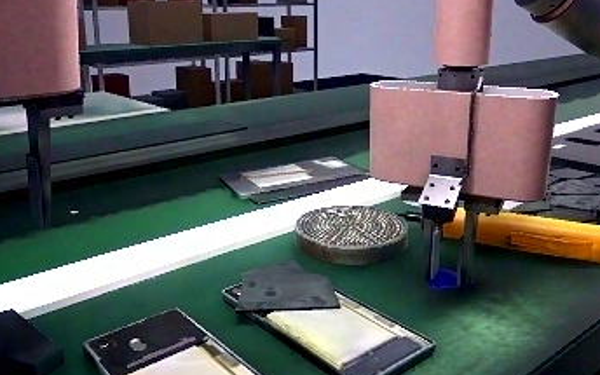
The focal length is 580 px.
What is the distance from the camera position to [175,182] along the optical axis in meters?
0.829

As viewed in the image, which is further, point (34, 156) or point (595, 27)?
point (595, 27)

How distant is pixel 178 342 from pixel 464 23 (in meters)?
0.316

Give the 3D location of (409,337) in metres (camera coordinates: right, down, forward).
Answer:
(0.078, 0.106, 0.429)

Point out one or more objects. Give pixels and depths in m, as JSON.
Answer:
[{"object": "orange electric screwdriver", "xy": [518, 238], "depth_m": 0.573}, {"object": "round grey disc", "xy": [330, 234], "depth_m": 0.581}, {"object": "grey polygonal slab", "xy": [290, 283], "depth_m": 0.500}]

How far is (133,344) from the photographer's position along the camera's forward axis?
1.382 feet

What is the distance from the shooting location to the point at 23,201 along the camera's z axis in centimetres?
75.6

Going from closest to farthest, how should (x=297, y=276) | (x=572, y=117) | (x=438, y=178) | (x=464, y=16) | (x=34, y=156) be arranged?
(x=34, y=156) < (x=464, y=16) < (x=438, y=178) < (x=297, y=276) < (x=572, y=117)

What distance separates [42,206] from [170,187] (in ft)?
1.415

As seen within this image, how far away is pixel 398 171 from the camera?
0.494 metres

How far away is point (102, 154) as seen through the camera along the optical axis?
928 mm

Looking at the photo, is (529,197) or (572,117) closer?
(529,197)

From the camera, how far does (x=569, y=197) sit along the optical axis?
68.7 centimetres

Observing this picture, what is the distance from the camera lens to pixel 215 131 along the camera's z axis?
1.068 metres

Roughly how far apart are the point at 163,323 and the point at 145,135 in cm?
65.4

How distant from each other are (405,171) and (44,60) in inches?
11.51

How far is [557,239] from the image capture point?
55.4cm

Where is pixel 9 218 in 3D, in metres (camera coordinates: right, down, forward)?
(-0.348, 0.036, 0.698)
